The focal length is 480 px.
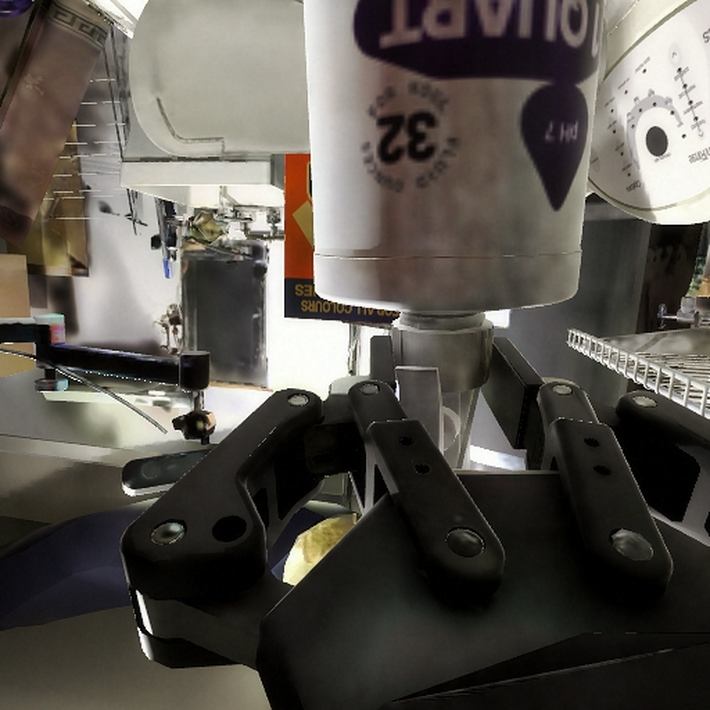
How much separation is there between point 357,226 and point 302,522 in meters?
1.715

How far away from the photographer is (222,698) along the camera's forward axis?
1677 mm

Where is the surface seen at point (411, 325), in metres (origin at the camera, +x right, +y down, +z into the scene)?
(0.017, -0.009, 0.150)

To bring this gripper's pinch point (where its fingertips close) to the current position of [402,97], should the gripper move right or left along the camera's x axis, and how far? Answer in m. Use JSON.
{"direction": "left", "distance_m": 0.018}

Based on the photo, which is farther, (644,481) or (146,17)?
(146,17)

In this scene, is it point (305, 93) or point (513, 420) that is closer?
point (513, 420)

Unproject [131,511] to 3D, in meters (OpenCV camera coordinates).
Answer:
(-0.855, 0.596, 1.851)

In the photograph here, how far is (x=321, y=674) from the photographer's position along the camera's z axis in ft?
0.199

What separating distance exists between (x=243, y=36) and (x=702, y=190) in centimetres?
37.6

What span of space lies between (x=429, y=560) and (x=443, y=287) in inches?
2.56

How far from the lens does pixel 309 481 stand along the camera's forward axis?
12.4 cm

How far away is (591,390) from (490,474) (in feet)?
3.389

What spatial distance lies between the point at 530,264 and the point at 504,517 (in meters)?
0.061

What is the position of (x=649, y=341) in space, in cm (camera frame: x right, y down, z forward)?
(37.5, -1.7, 61.7)

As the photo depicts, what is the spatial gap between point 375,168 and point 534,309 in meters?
0.949

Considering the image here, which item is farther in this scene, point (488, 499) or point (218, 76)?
point (218, 76)

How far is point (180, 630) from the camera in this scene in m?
0.080

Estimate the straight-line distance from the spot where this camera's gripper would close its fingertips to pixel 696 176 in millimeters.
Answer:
352

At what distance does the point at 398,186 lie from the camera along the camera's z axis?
0.113 m

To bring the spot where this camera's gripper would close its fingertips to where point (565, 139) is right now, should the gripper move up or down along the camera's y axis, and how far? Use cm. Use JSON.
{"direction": "up", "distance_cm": 5.2}

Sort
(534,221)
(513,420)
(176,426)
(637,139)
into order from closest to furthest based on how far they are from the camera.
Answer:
(534,221)
(513,420)
(637,139)
(176,426)

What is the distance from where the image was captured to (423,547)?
2.88 inches

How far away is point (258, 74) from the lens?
1.209ft

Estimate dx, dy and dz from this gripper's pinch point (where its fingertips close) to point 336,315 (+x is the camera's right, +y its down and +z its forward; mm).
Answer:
(-49, -45, 367)

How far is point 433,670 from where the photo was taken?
6.1 cm

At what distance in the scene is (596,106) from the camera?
489mm

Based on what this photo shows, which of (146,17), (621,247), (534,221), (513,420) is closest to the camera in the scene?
(534,221)
